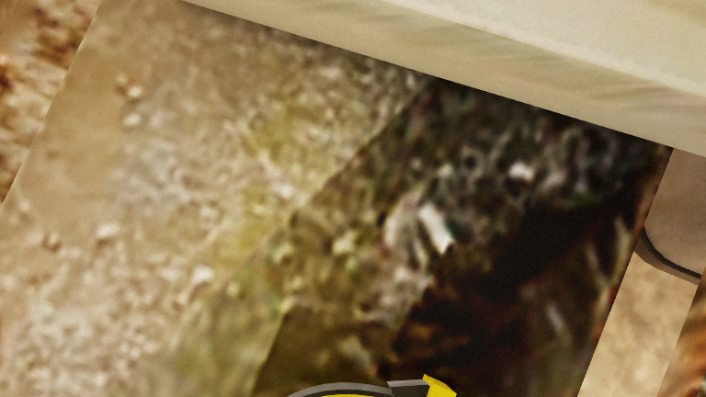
The camera's distance to the surface at 676,164 is greater than its distance to the surface at 703,145 by 63.4 cm.
The camera sees the surface at 333,24 at a depth of 19.8 cm.
Judging by eye, the surface at 264,18 is 21.0 cm from the camera.
Relative to the camera, the surface at 467,13 sits at a depth of 17.2 cm.
From where the picture was taken, the surface at 616,117 is about 20.5 cm away.
The real-world distance between the surface at 703,145 and the surface at 616,117 is approximately 2.5 cm.
In camera coordinates, the surface at 582,0 has a depth of 17.3 cm.
